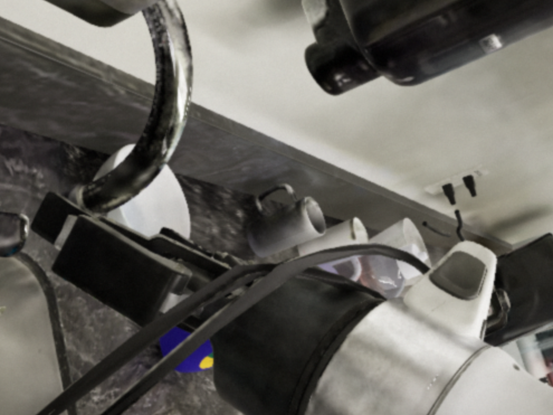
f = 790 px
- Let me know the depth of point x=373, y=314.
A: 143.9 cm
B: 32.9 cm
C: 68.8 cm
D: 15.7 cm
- B
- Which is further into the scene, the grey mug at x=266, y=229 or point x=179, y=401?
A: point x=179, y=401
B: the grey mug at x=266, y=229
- B
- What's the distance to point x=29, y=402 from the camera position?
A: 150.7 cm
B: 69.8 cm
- B
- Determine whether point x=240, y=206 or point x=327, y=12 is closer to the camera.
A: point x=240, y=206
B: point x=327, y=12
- B
